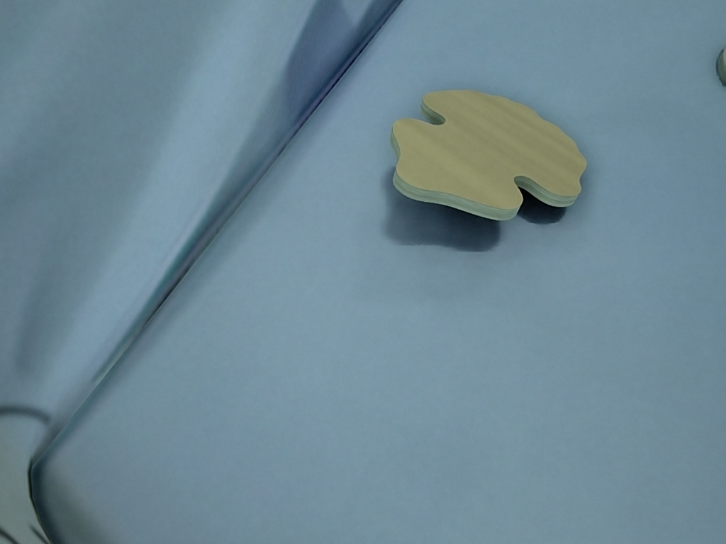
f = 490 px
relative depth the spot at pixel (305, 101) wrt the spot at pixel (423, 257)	0.041 m
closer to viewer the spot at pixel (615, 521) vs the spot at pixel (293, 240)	the spot at pixel (615, 521)
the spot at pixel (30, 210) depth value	0.104 m
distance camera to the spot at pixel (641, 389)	0.112 m
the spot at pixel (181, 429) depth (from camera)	0.123 m
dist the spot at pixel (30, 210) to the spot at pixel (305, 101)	0.104 m
